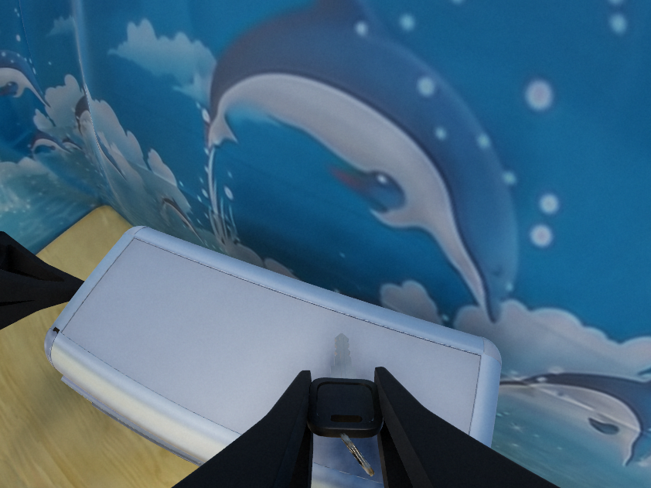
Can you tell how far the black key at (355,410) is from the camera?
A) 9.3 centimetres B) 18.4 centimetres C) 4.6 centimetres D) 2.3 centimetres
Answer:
A
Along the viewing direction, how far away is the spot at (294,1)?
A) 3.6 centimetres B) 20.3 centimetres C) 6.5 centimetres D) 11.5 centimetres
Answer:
D
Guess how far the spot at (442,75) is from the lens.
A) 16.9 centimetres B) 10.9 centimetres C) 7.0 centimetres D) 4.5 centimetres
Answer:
B
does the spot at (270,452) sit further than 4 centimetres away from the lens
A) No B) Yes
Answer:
B
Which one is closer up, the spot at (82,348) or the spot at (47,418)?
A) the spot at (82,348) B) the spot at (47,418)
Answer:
A
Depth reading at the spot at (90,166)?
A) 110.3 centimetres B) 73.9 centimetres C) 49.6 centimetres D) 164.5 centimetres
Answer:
C
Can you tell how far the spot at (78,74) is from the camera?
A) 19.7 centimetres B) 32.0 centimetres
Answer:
B
